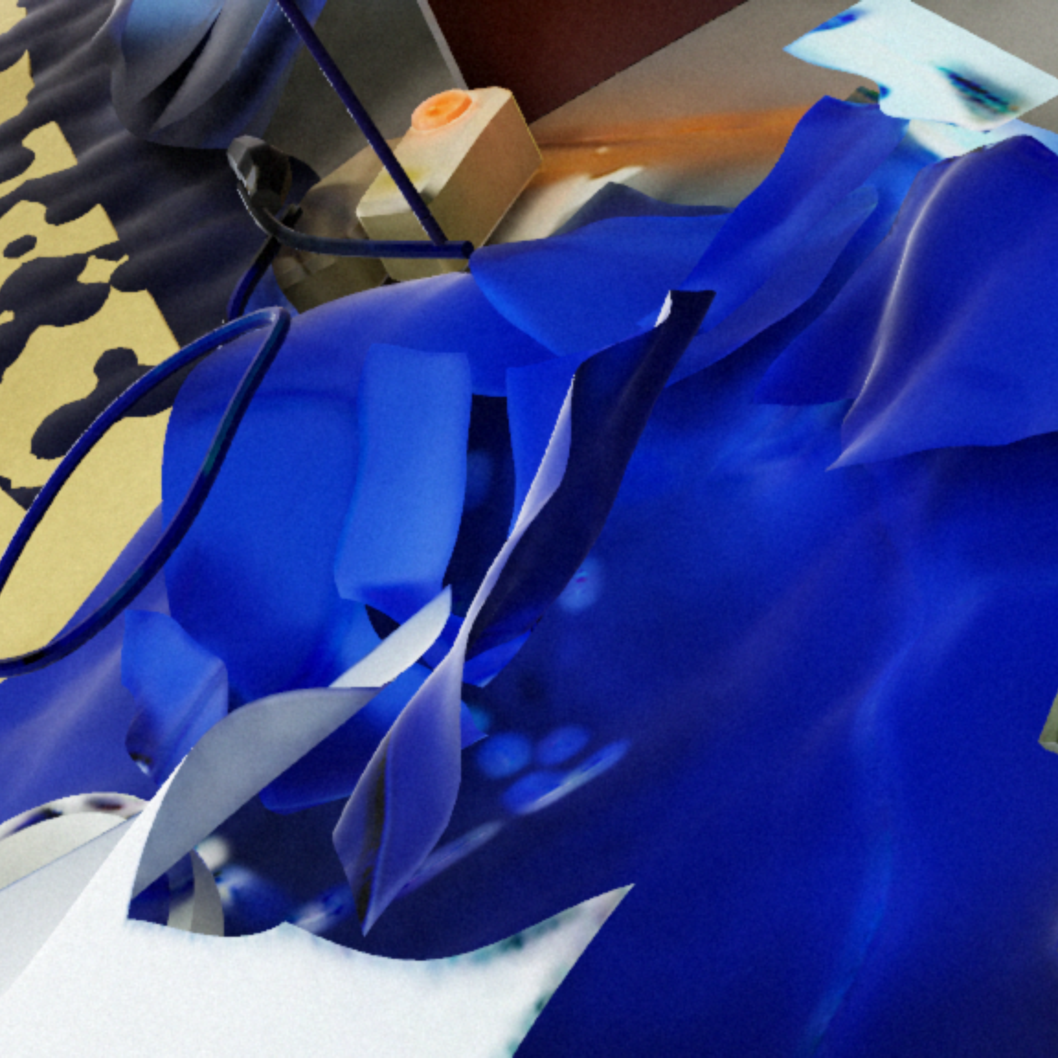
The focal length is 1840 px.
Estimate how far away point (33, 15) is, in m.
0.889
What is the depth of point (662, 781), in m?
0.315
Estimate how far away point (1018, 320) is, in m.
0.304
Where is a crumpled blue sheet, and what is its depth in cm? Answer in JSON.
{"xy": [551, 401], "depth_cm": 38.2}
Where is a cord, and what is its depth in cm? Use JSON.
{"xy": [349, 96], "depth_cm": 46.7}
